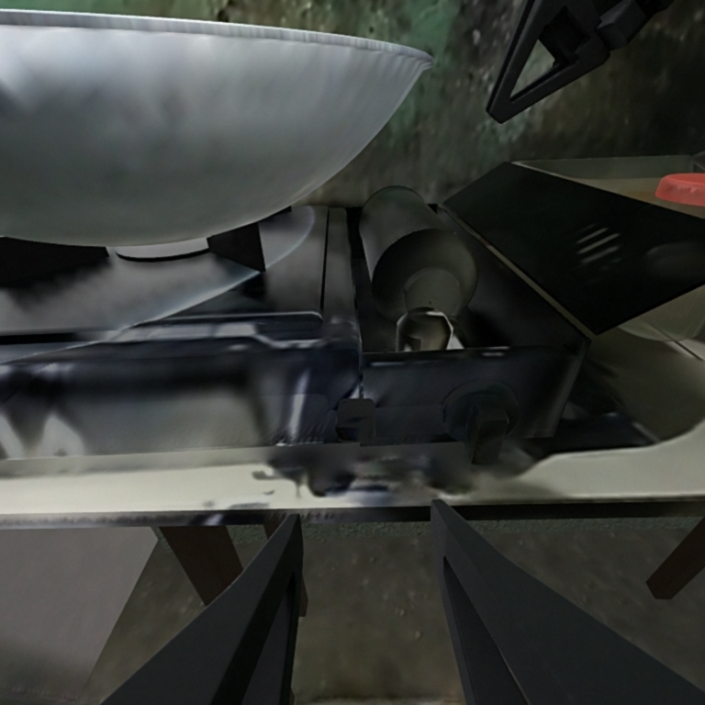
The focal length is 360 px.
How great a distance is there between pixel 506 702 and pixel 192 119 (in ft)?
0.54

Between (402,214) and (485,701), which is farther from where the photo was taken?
(402,214)

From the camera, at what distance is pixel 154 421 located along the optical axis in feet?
0.51

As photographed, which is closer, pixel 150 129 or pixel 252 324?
pixel 150 129

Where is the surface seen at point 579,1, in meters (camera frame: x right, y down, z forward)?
(0.156, -0.241, 0.246)

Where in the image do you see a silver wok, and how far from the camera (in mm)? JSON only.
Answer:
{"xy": [162, 173], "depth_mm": 120}

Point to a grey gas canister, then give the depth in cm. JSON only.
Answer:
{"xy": [431, 274], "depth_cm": 20.0}

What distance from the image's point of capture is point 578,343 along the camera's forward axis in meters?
0.14

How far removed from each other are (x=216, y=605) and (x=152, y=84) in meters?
0.12

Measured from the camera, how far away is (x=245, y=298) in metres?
0.17

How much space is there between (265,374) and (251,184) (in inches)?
3.06

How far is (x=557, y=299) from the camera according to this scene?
0.16 m

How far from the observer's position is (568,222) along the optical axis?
0.655 ft

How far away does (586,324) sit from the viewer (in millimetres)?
145

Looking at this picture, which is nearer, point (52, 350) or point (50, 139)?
point (50, 139)

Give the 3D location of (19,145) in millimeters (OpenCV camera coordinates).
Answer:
(-90, -56, 97)

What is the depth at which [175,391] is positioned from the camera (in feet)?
0.48

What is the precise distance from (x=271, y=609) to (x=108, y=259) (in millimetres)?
225

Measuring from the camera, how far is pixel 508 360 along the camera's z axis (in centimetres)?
14.6
